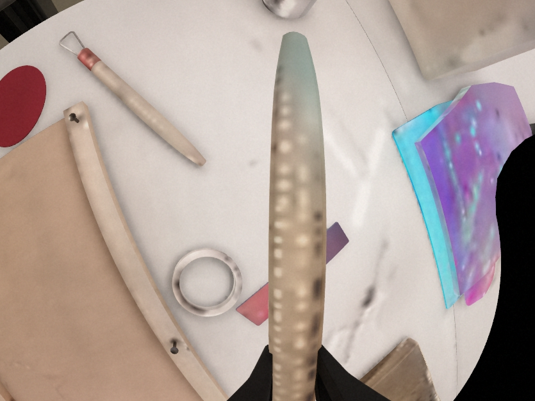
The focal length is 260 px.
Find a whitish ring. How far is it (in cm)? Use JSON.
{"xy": [195, 308], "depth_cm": 21.8}
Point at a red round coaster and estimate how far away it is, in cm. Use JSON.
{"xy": [18, 89], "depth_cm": 16.2}
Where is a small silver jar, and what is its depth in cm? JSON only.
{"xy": [288, 7], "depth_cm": 22.7}
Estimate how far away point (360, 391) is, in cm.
6.8
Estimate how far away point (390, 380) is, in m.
0.273
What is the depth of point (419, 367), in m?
0.290
